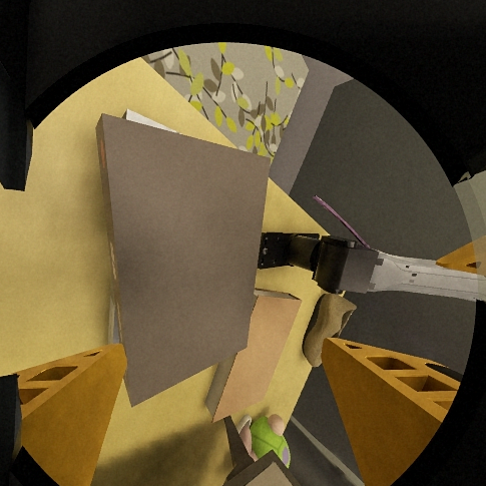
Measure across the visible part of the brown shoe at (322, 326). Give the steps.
Physical span: about 21.5 cm
Endpoints: (305, 357), (341, 296)
Apparent span = sqrt((341 - 305)^2 + (357 - 296)^2) = 71 px
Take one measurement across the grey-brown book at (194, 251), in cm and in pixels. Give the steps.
Physical span: about 16.5 cm
Endpoints: (110, 261), (259, 244)
Apparent span = sqrt((259 - 110)^2 + (261 - 244)^2) = 150 px
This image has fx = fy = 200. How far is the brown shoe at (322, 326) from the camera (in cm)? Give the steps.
Distance = focal length * physical span / apparent span = 200 * 21.5 / 71 = 60.6 cm
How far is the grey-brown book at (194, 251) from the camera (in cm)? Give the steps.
Distance = focal length * physical span / apparent span = 200 * 16.5 / 150 = 22.0 cm
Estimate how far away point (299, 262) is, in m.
0.374
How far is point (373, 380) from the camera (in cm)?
6.2
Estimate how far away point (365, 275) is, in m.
0.292
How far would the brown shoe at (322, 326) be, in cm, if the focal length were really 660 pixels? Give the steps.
Distance = focal length * physical span / apparent span = 660 * 21.5 / 71 = 199.9 cm
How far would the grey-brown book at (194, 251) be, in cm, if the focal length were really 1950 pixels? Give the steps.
Distance = focal length * physical span / apparent span = 1950 * 16.5 / 150 = 214.5 cm
